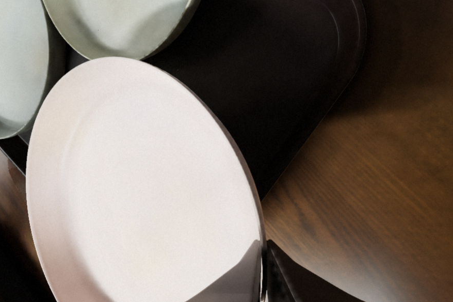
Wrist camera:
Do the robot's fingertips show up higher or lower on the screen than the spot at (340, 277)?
higher
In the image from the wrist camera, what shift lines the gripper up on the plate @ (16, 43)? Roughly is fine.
10 inches left and 2 inches up
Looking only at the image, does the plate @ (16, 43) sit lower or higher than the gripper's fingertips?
higher
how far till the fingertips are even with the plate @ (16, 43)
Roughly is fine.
about 8 inches
